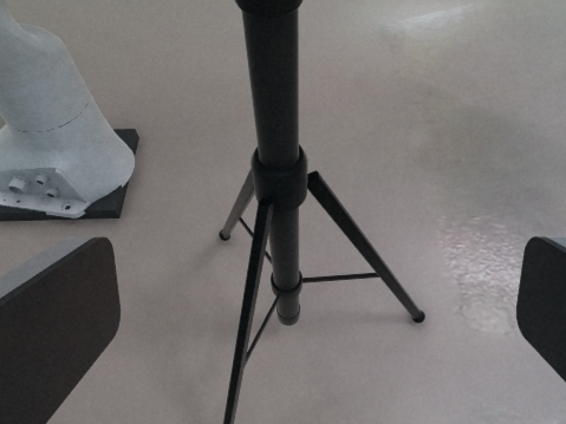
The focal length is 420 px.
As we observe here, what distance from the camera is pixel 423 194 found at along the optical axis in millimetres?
679

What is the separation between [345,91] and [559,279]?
79.1cm

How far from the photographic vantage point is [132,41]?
92.8 cm

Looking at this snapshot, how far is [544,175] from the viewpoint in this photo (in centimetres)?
69.2

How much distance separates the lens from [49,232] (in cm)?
66.3

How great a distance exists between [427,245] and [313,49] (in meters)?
0.504

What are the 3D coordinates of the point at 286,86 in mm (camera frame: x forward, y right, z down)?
(217, 2, -64)

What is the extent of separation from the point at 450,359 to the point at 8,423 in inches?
22.08

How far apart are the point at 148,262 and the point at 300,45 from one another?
1.852ft

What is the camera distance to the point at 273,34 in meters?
0.191

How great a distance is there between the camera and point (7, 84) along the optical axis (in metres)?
0.491

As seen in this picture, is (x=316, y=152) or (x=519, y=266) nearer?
(x=519, y=266)

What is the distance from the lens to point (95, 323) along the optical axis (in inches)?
3.23

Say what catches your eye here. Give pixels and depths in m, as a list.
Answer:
- black phone stand (267, 67): 0.206 m

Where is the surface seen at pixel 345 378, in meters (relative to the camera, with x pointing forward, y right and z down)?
(0.526, 0.079, 0.208)

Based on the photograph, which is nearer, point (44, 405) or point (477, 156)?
point (44, 405)

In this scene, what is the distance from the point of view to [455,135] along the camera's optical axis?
749 millimetres
